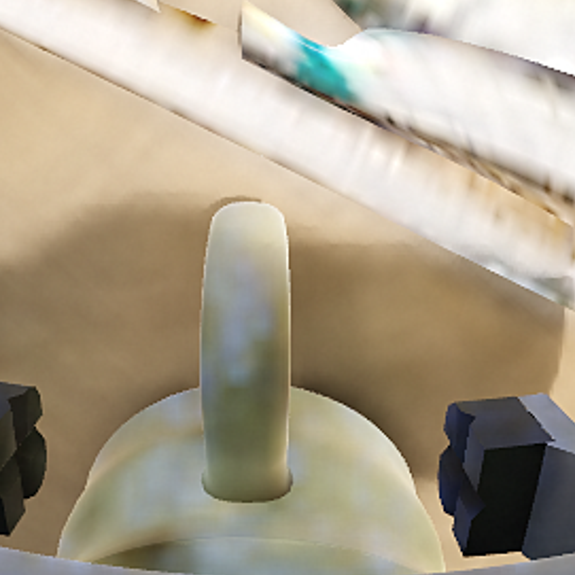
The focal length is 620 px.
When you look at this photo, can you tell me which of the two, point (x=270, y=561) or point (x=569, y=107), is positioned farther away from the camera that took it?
Point (x=569, y=107).
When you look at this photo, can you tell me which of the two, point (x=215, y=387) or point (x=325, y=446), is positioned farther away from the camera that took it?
Point (x=325, y=446).
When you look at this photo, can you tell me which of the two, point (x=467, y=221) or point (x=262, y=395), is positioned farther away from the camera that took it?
Point (x=467, y=221).
